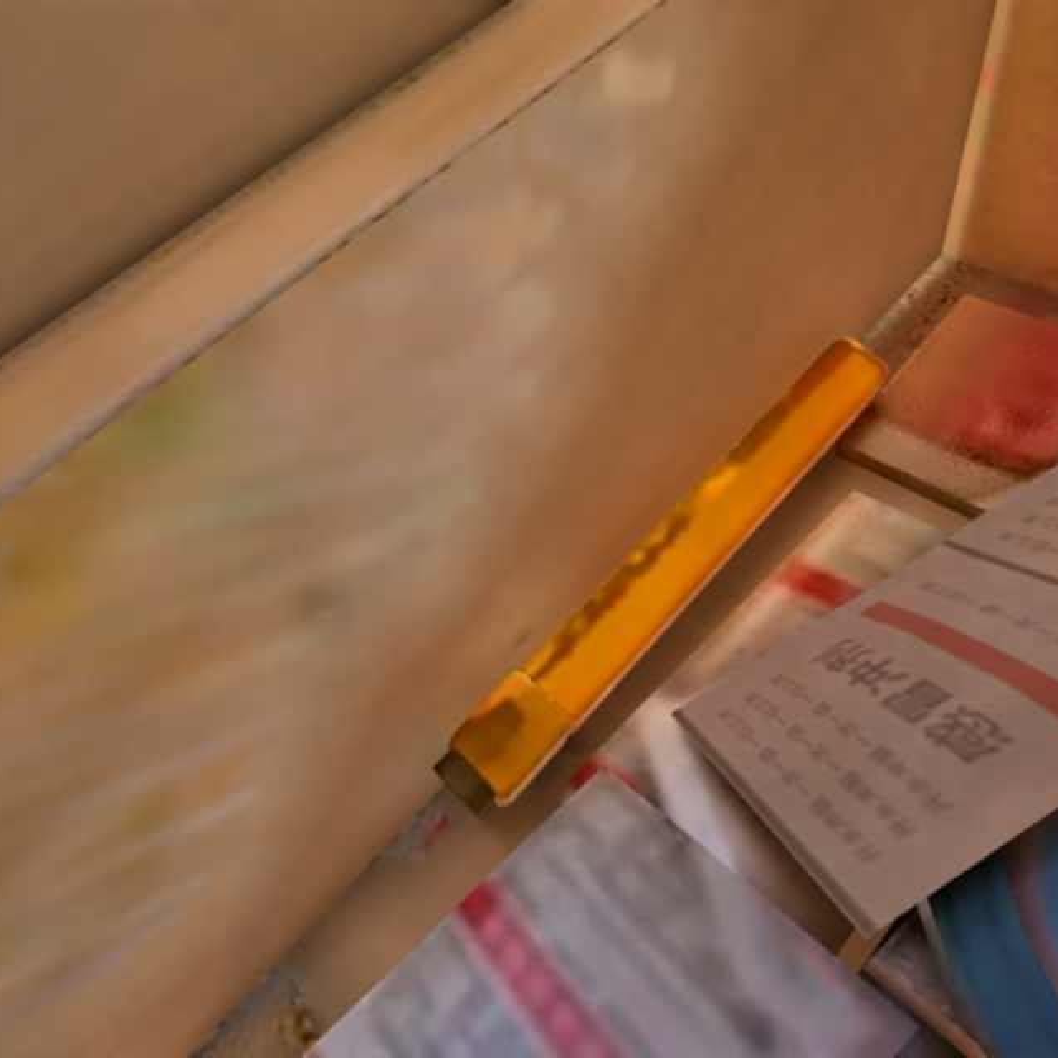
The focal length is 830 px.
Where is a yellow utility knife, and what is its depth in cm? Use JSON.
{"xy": [749, 485], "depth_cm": 16.9}
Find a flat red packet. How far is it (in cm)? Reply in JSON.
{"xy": [961, 430], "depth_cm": 18.6}
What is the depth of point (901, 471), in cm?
18.3
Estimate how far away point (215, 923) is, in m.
0.14
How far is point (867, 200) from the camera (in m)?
0.18
